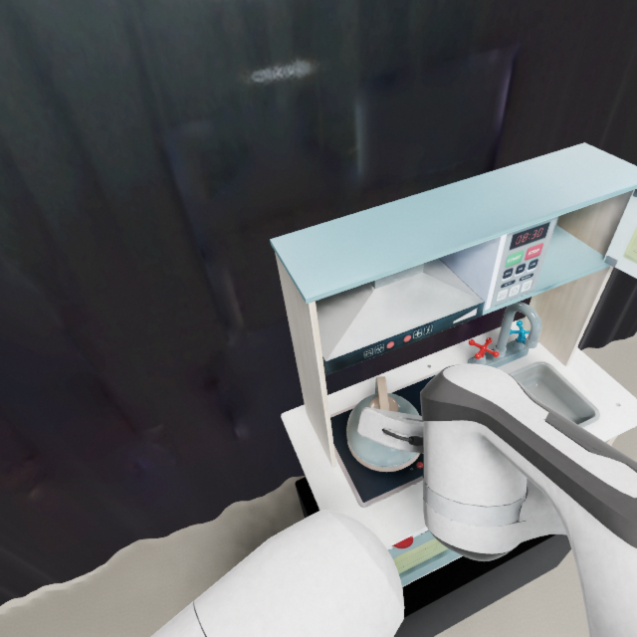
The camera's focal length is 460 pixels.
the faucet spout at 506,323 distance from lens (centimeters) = 82.3
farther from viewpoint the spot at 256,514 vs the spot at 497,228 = spot at 256,514
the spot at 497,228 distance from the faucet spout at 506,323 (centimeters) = 31.7
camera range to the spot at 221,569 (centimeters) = 142.2
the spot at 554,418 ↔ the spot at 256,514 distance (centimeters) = 137.6
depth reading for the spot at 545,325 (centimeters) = 89.0
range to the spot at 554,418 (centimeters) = 35.4
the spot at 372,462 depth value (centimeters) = 73.0
